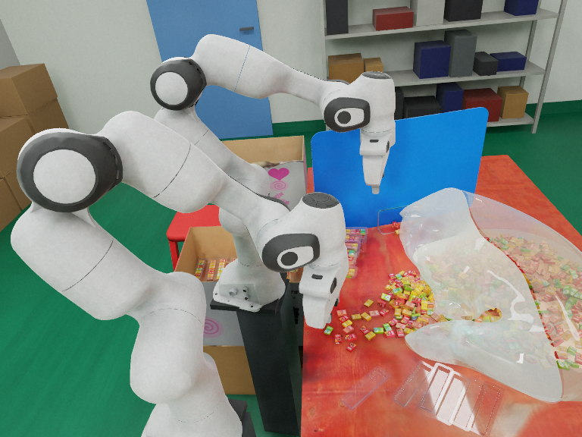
- If you stretched a string from the clear plastic tray seen at (380, 375) straight to point (30, 372), how long would it be?
A. 1.05 m
B. 1.79 m
- B. 1.79 m
- Give me the range from the camera to the plastic bag seen at (530, 364).
A. 0.22 m
B. 0.45 m
C. 0.90 m
D. 0.11 m
- C. 0.90 m
- How do point (173, 73) and the clear plastic tray seen at (380, 375) compare, which is closer to the camera?
A. the clear plastic tray seen at (380, 375)
B. point (173, 73)
- B. point (173, 73)
- I want to know how far point (289, 360) is from the camera.
A. 1.38 m
B. 0.84 m
C. 2.27 m
D. 0.51 m
- A. 1.38 m
- distance camera point (119, 337)
A. 2.11 m
B. 1.44 m
- A. 2.11 m
- How far apart, point to point, are point (173, 73) and the plastic bag seen at (530, 364)?
A. 1.85 m
B. 3.46 m
C. 0.53 m
D. 0.99 m
- D. 0.99 m
- Point (207, 216): less than 0.9 m from camera?
A. No
B. Yes
- A. No
